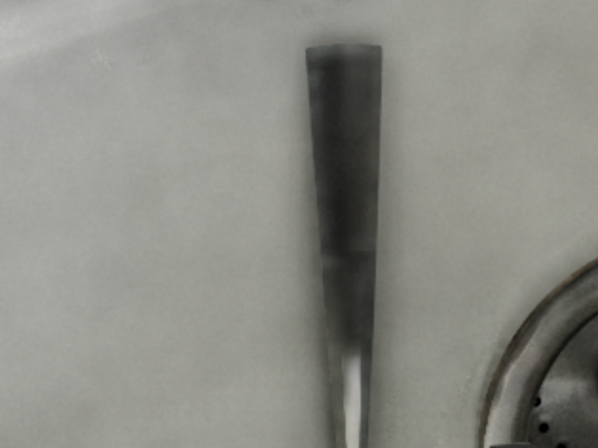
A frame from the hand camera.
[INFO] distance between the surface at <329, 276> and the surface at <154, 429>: 63 mm
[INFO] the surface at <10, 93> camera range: 243 mm
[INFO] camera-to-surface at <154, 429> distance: 258 mm
